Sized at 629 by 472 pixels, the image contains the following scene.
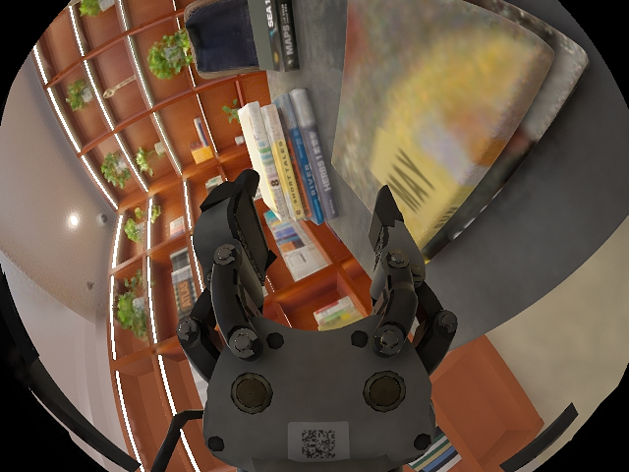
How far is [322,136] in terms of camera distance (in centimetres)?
34.3

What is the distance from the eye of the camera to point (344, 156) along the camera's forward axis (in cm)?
23.4

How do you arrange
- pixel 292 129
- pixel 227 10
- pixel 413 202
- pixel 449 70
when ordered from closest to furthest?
pixel 449 70
pixel 413 202
pixel 292 129
pixel 227 10

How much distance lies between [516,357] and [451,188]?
55.39 inches

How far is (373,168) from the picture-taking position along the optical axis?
0.648 ft

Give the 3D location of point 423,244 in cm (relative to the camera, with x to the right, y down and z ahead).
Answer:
(9.6, 0.7, 19.1)

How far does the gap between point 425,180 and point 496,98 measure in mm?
80

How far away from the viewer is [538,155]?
88mm

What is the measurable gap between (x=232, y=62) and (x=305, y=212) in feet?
2.41

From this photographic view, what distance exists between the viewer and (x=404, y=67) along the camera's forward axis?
0.11 meters

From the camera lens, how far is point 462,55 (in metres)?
0.08

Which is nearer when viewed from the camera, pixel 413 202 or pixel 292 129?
pixel 413 202

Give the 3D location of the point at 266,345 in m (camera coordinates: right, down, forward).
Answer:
(-0.015, 0.034, 0.065)

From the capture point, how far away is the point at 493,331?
3.147 feet

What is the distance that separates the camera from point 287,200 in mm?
405

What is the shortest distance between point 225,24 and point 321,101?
70.3 centimetres

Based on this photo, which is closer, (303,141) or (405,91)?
(405,91)
